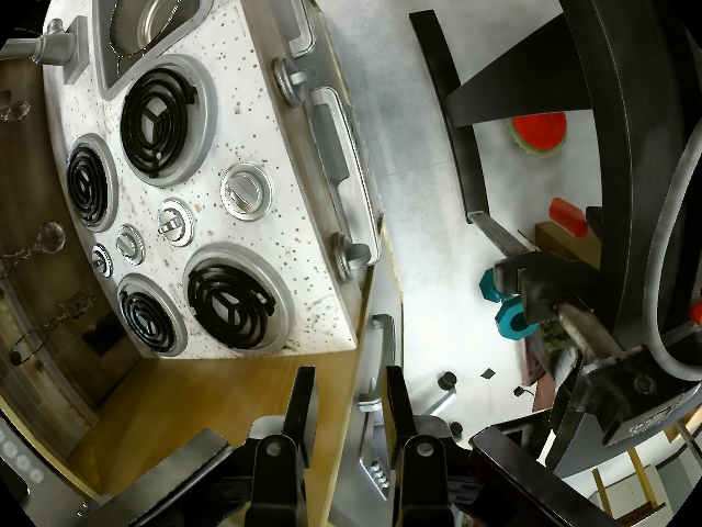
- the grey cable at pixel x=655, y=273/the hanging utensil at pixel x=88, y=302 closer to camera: the grey cable
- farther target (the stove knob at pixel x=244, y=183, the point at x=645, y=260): the stove knob at pixel x=244, y=183
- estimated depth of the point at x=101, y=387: 0.28 m
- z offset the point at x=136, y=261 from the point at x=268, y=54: 0.07 m
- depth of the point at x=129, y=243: 0.26 m
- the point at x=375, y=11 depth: 0.55 m
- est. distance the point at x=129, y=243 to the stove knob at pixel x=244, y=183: 0.18 m
